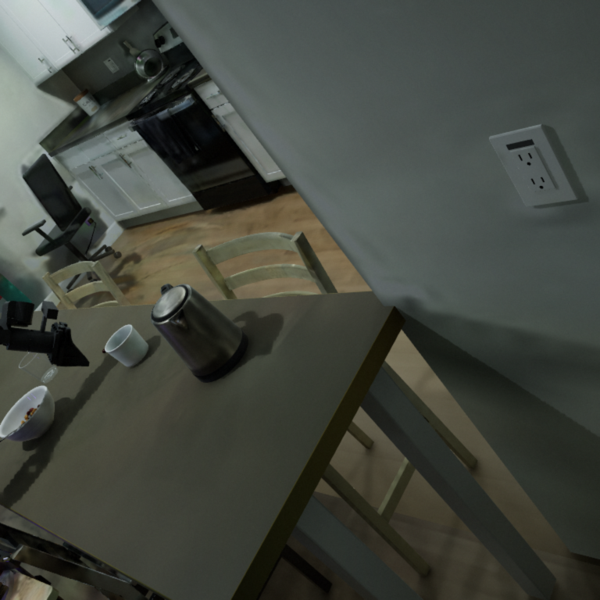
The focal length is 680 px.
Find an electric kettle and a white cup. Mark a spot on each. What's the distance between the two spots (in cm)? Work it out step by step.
Electric kettle: pixel (177, 319), depth ≈ 132.7 cm
White cup: pixel (131, 350), depth ≈ 168.3 cm
Offset across the image ≈ 19.9 cm
Depth offset = 168.3 - 132.7 = 35.6 cm
Straight-line distance = sqrt(offset across the image^2 + depth offset^2) = sqrt(19.9^2 + 35.6^2) = 40.8 cm
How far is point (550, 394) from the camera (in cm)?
119.3
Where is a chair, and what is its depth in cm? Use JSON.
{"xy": [215, 276], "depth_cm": 193.7}
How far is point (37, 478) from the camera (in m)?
1.596
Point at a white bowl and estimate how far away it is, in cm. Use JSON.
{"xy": [47, 407], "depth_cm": 172.5}
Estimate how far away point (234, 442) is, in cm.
122.7
